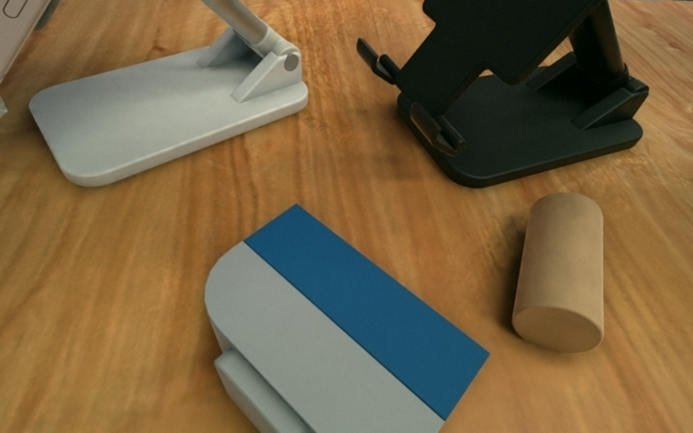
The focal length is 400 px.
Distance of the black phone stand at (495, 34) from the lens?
0.142 m.
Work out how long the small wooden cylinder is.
0.054 m.
